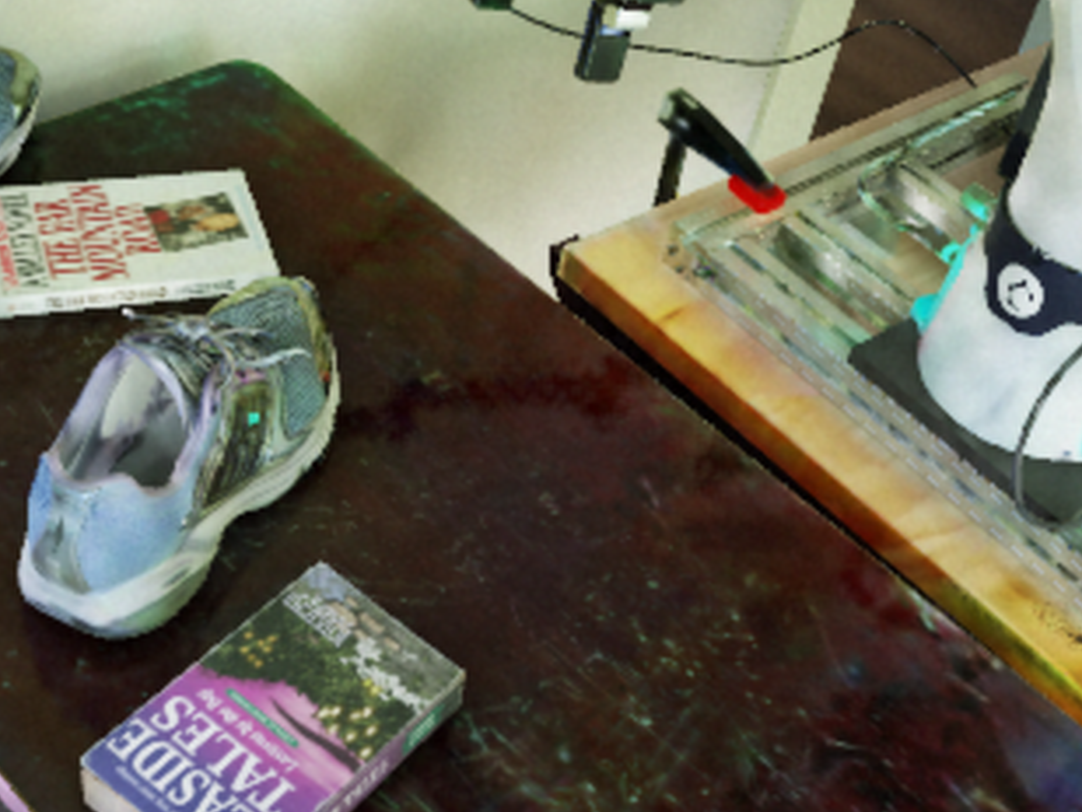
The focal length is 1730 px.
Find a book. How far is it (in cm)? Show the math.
Location: (316, 712)
Opposite edges: (199, 659), (347, 811)
Span in the image = √((347 - 199)² + (811 - 659)²) = 212 px
Actual span ≈ 10.8 cm
Depth = focal length × actual span / span in the image = 1730 × 10.8 / 212 = 88.1 cm
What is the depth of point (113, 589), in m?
0.887
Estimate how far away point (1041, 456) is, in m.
1.108
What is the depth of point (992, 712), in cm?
99.8
